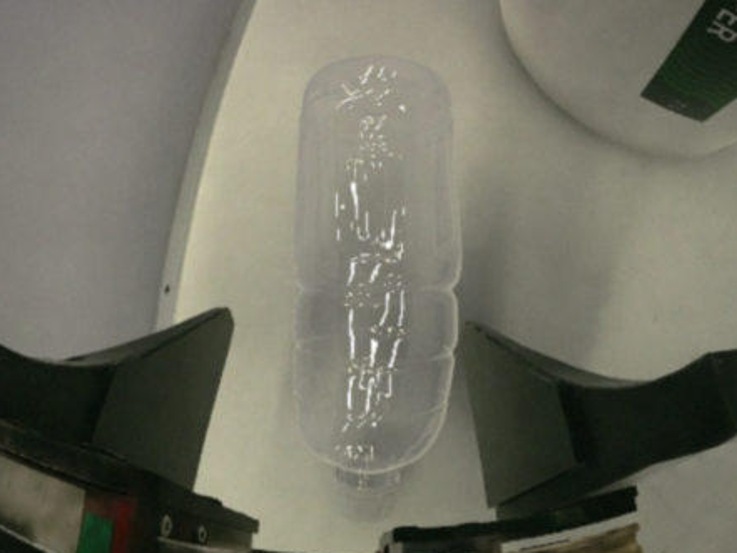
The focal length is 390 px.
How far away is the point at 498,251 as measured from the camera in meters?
0.18

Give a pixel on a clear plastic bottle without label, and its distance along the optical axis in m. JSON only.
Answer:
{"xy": [368, 189], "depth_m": 0.129}

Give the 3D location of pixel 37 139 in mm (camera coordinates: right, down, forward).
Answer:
(-177, -75, 145)

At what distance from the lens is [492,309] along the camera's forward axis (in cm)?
17.8

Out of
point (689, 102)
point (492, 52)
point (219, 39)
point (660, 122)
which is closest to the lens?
point (689, 102)

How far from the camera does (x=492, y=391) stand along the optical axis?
11.5cm

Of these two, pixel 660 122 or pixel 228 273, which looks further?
pixel 228 273

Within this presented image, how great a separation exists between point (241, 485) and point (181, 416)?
0.17m

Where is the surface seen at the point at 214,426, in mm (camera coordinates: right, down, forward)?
(-105, 103, 237)

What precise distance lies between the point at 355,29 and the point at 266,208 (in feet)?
0.40

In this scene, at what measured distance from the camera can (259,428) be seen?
22.4 centimetres

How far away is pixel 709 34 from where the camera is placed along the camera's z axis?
0.05 meters

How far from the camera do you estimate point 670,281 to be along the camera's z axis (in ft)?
0.48

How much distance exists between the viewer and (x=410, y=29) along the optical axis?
187 mm

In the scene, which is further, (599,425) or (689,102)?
(689,102)

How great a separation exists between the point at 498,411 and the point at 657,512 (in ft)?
0.51

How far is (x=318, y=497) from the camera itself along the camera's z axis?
21.1cm

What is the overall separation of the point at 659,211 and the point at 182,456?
0.733ft
